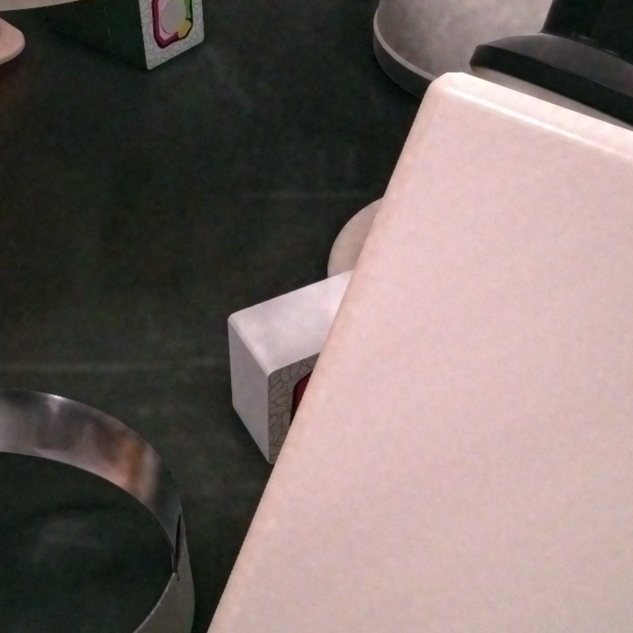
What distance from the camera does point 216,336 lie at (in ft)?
0.780

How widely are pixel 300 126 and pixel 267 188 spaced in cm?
4.4

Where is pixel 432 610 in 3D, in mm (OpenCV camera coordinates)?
(12, 31, 84)

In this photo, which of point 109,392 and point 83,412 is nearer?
point 83,412

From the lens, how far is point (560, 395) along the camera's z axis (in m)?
0.076

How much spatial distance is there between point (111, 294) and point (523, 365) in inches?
7.51

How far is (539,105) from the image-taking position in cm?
7.6

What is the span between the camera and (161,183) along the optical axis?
290 millimetres

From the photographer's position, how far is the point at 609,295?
73mm

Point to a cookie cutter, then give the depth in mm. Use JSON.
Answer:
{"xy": [1, 432], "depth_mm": 125}

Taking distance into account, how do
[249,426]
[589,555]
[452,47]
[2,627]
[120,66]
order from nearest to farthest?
[589,555] < [2,627] < [249,426] < [452,47] < [120,66]

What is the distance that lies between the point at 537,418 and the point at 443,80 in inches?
1.35

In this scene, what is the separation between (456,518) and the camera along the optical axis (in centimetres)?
8.2

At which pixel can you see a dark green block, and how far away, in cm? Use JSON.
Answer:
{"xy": [94, 19], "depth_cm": 34.7}

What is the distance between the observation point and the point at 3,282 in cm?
25.1

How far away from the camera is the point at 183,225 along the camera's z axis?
0.898 ft

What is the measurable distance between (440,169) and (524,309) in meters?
0.016

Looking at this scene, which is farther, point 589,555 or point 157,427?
point 157,427

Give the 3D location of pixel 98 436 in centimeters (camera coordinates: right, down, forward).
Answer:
(-3.6, 2.0, 13.3)
